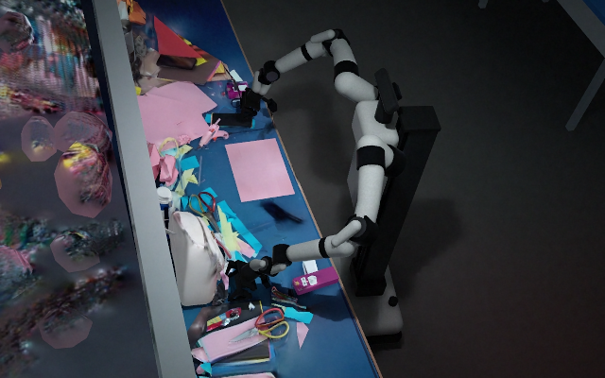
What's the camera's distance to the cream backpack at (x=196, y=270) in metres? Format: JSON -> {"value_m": 2.17}
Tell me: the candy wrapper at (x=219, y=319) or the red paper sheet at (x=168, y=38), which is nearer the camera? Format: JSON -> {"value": "candy wrapper"}
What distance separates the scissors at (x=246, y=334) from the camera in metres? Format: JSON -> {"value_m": 2.23}
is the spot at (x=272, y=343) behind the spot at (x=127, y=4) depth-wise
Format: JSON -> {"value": false}
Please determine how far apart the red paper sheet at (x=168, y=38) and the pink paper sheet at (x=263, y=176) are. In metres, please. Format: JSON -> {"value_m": 0.90}
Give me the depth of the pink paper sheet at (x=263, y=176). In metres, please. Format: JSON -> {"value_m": 2.67}
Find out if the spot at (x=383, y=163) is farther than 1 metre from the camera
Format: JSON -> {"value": true}
